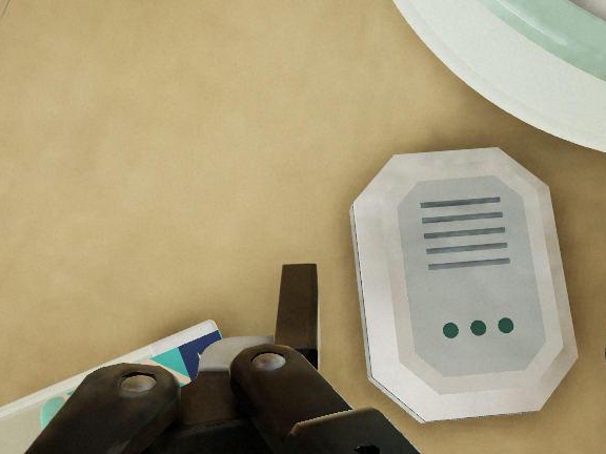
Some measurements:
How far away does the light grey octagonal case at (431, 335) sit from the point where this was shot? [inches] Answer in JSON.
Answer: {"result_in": 6.9}
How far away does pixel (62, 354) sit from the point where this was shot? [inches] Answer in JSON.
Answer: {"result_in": 7.6}
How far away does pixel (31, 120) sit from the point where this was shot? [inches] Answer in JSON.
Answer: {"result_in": 8.1}
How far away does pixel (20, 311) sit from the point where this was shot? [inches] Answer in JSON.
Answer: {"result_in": 7.7}
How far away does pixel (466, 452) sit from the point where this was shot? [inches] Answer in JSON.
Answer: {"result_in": 7.5}
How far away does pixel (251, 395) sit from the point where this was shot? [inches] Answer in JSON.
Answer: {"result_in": 4.4}
